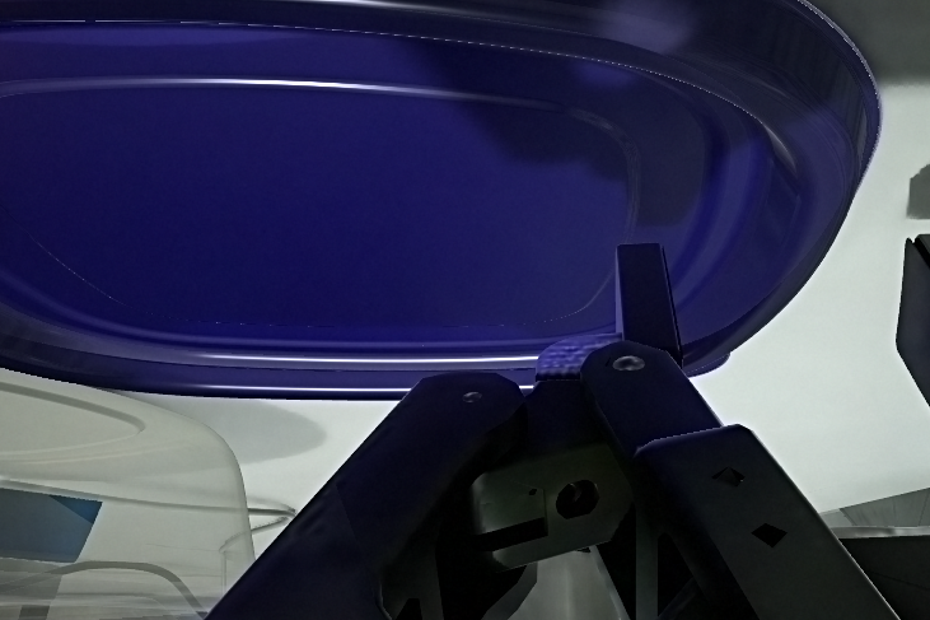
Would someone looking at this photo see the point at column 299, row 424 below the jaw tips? Yes.
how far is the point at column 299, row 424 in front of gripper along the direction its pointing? That'd be 12.0 cm.
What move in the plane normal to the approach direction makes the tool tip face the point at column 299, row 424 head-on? Shift it 12.0 cm left and 10.3 cm down.
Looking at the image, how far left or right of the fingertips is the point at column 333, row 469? Roughly 12.7 cm left.
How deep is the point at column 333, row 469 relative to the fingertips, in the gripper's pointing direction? Around 17.2 cm to go.
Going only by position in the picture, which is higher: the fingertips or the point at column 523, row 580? In the picture, the fingertips appear higher than the point at column 523, row 580.
